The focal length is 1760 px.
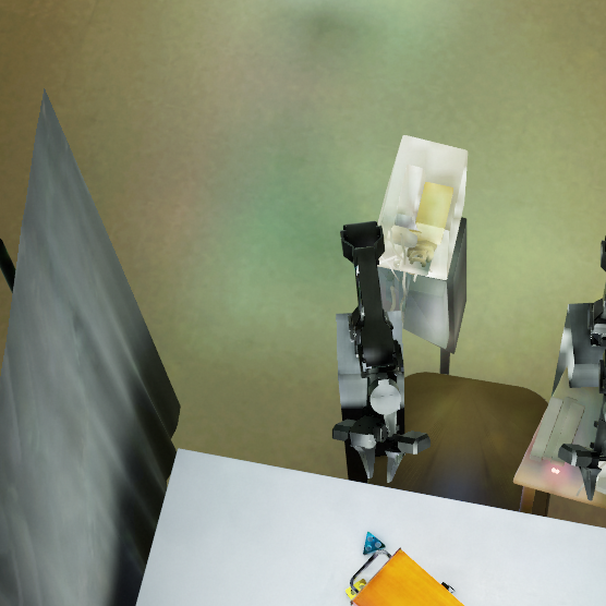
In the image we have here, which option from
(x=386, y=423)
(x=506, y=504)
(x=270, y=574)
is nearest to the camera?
(x=386, y=423)

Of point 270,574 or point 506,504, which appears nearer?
point 270,574

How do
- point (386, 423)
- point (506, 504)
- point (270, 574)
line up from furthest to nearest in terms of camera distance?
point (506, 504)
point (270, 574)
point (386, 423)

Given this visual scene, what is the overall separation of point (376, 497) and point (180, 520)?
39.9 cm

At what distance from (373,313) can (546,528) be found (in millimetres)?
603

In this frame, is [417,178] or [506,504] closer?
[417,178]

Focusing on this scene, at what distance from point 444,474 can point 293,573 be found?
2.359 ft

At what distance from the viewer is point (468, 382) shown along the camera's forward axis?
14.022 feet

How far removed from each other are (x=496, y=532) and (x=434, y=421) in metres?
0.685

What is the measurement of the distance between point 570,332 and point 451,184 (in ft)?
1.366

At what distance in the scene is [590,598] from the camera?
11.528ft

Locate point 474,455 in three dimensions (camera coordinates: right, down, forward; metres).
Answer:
(0.407, 0.359, 4.199)

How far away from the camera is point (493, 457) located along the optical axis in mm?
4194

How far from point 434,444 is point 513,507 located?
0.787 feet

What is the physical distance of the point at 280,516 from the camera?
3621mm

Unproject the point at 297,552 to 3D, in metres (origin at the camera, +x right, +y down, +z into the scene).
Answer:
(-0.011, 0.497, 3.588)

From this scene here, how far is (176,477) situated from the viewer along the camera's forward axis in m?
3.667

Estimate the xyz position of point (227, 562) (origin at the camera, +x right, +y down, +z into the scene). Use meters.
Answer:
(-0.150, 0.517, 3.588)

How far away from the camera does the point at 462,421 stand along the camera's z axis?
166.66 inches

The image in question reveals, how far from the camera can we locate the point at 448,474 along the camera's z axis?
164.70 inches

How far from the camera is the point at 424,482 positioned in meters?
4.179

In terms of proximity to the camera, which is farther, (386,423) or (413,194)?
(413,194)

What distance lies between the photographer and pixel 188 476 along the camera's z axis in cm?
366.7
